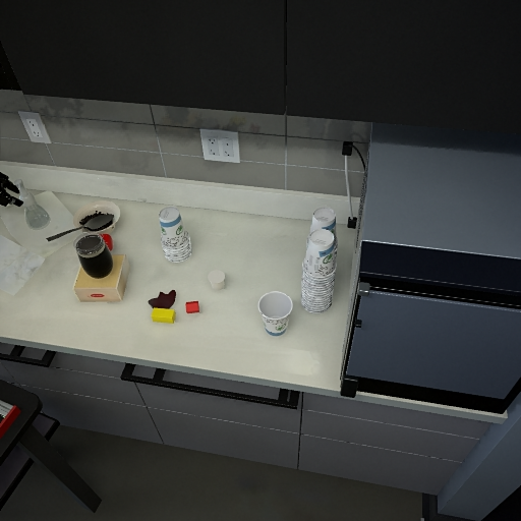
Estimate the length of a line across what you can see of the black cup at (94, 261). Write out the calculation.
Actual size ≈ 8.2 cm
Edges: (82, 266), (111, 256)
Size in pixels = sqrt((111 - 82)^2 + (266 - 256)^2) = 31 px
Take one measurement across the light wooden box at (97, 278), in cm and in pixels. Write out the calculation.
Actual size ≈ 14.7 cm
Edges: (75, 278), (127, 278)
Size in pixels = 127 - 75 = 52 px
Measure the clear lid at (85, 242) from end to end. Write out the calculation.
Actual size ≈ 8.5 cm
Edges: (73, 242), (103, 242)
Size in pixels = 103 - 73 = 30 px
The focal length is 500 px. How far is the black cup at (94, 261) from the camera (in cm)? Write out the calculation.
Distance = focal length * actual size / size in pixels = 500 * 8.2 / 31 = 132.3 cm
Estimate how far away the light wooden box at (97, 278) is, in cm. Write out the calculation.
Distance = focal length * actual size / size in pixels = 500 * 14.7 / 52 = 141.3 cm
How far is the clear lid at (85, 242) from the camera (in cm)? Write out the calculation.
Distance = focal length * actual size / size in pixels = 500 * 8.5 / 30 = 141.7 cm
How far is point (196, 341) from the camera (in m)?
1.364
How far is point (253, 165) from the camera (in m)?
1.553
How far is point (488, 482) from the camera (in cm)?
143.9
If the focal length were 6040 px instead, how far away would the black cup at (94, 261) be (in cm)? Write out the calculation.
Distance = focal length * actual size / size in pixels = 6040 * 8.2 / 31 = 1597.7 cm
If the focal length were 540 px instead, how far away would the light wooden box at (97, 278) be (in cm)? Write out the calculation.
Distance = focal length * actual size / size in pixels = 540 * 14.7 / 52 = 152.7 cm
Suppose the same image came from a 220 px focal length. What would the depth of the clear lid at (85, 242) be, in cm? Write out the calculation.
Distance = focal length * actual size / size in pixels = 220 * 8.5 / 30 = 62.3 cm
